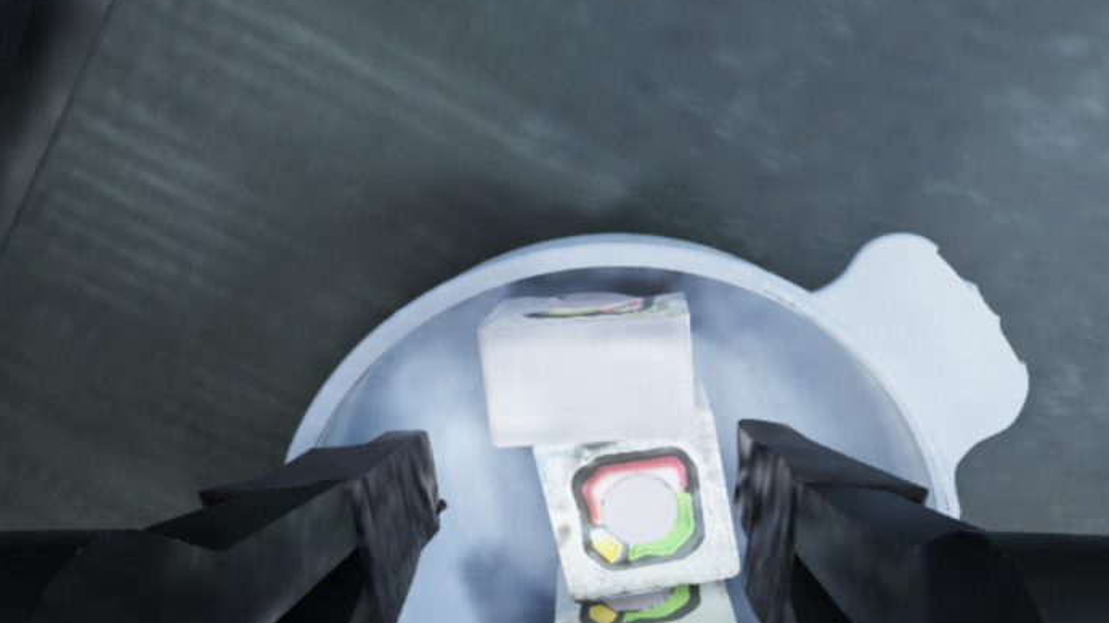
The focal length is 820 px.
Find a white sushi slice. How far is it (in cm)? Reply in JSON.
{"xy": [599, 387], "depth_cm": 14.4}
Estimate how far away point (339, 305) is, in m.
0.182
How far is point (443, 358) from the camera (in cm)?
17.6
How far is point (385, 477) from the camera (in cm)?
11.0
